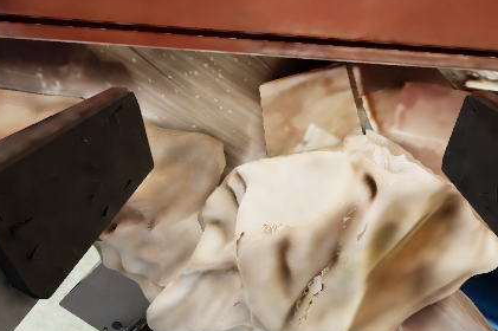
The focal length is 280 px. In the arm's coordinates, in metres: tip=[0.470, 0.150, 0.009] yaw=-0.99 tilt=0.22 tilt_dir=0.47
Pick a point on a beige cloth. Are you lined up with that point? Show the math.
Beige cloth: pixel (304, 260)
Going straight down, the gripper lands at: (290, 94)
Error right in the picture: about 0.004 m
Error up in the picture: about -0.061 m
Picture right, in the arm's axes = (cos(yaw), sin(yaw)) = (cos(-0.99), sin(-0.99)) = (0.549, -0.836)
Picture up, in the arm's axes = (-sin(yaw), cos(yaw)) = (0.836, 0.549)
Move = error right * picture right + error up * picture up = 0.004 * (0.549, -0.836) + (-0.061) * (0.836, 0.549) = (-0.049, -0.037) m
New position = tip + move = (0.470, 0.150) + (-0.049, -0.037) = (0.421, 0.113) m
Distance to move = sqrt((-0.049)^2 + (-0.037)^2) = 0.061 m
Lined up (within 0.02 m)? 0.061 >= 0.02, so no
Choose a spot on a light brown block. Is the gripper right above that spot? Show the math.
Light brown block: pixel (286, 111)
Going straight down, the gripper lands at: (290, 94)
Error right in the picture: about -0.002 m
Error up in the picture: about -0.011 m
Picture right, in the arm's axes = (cos(yaw), sin(yaw)) = (cos(-0.99), sin(-0.99)) = (0.549, -0.836)
Picture up, in the arm's axes = (-sin(yaw), cos(yaw)) = (0.836, 0.549)
Move = error right * picture right + error up * picture up = -0.002 * (0.549, -0.836) + (-0.011) * (0.836, 0.549) = (-0.010, -0.004) m
New position = tip + move = (0.470, 0.150) + (-0.010, -0.004) = (0.460, 0.146) m
Distance to move = sqrt((-0.010)^2 + (-0.004)^2) = 0.011 m
Lined up (within 0.02 m)? 0.011 < 0.02, so yes
